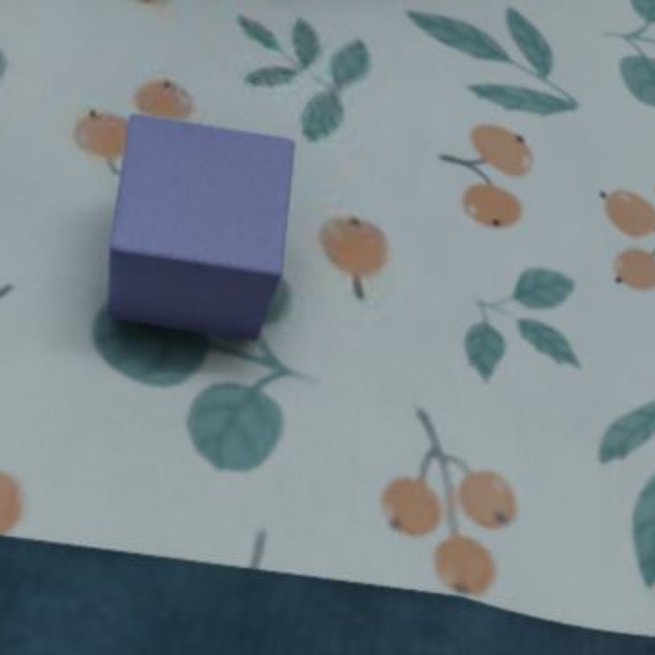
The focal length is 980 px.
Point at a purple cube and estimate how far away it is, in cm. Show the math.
Pixel: (221, 195)
Edges: (184, 329), (216, 125)
Size in the image = √((216 − 184)² + (329 − 125)²) = 206 px
True size ≈ 7.0 cm
Distance from the camera = focal length × true size / size in the image = 980 × 7.0 / 206 = 33.3 cm
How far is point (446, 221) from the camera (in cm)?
39.1
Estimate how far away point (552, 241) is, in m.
0.401
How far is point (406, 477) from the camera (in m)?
0.341
